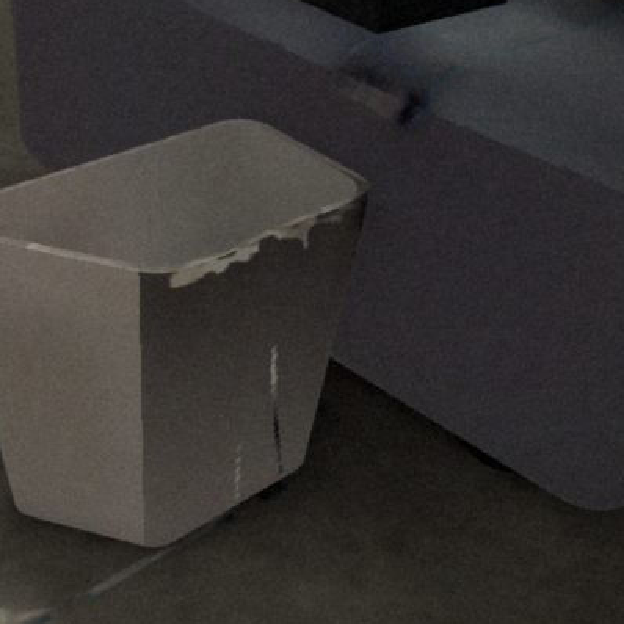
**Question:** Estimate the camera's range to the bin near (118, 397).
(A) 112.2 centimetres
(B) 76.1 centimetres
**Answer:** B

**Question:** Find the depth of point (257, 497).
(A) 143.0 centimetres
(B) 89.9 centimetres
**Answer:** B

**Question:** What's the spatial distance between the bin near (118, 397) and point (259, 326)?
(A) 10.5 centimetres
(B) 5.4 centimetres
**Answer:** A

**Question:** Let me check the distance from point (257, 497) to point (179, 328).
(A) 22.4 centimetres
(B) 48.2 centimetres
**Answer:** A

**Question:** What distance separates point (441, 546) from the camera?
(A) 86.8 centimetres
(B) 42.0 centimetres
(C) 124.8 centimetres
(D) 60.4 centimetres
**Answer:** A

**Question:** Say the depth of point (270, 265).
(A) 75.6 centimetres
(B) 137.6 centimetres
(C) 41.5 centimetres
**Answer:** A

